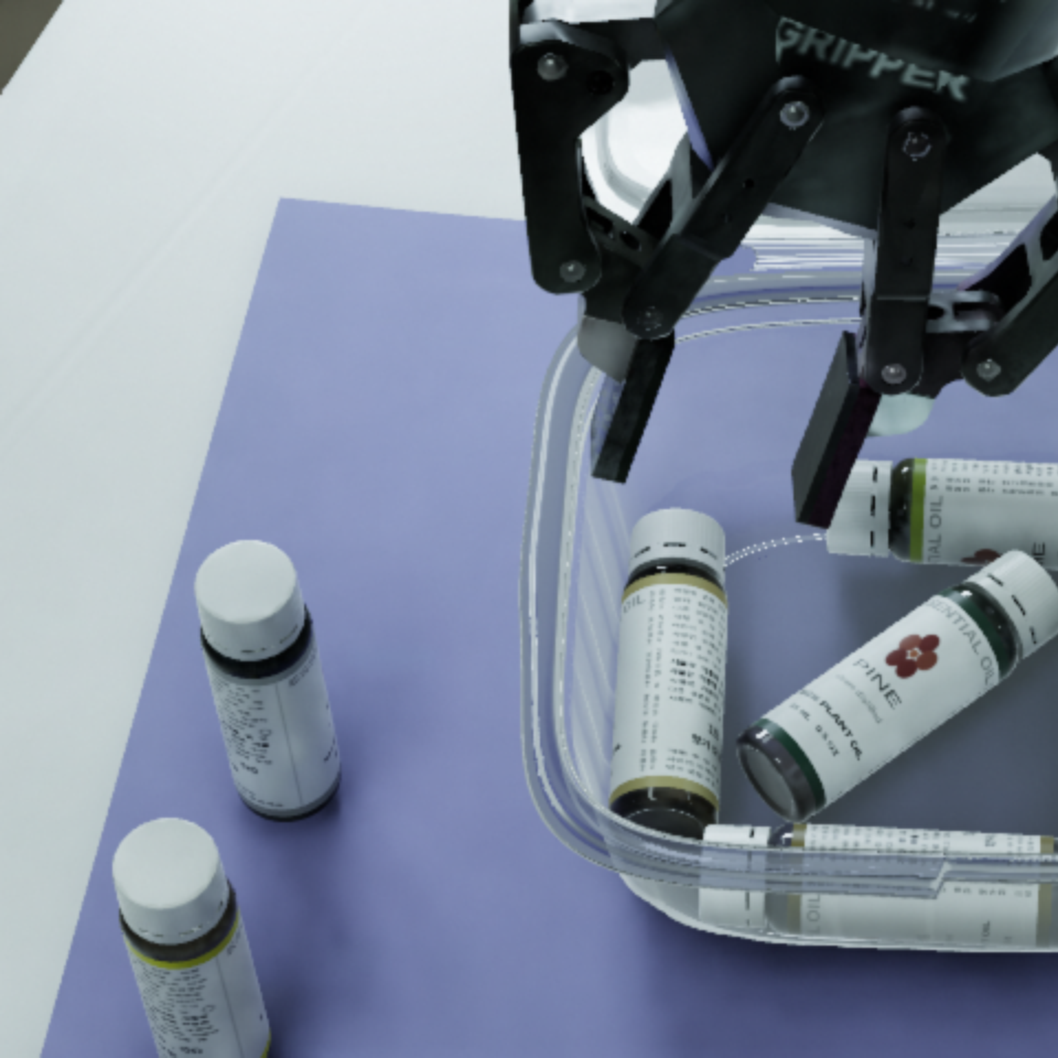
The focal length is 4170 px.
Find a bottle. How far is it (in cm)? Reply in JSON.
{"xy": [287, 708], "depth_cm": 87.9}
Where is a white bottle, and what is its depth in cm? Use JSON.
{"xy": [668, 768], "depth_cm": 89.1}
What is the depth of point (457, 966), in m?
0.90
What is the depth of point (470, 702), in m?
0.93
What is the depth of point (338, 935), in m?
0.90
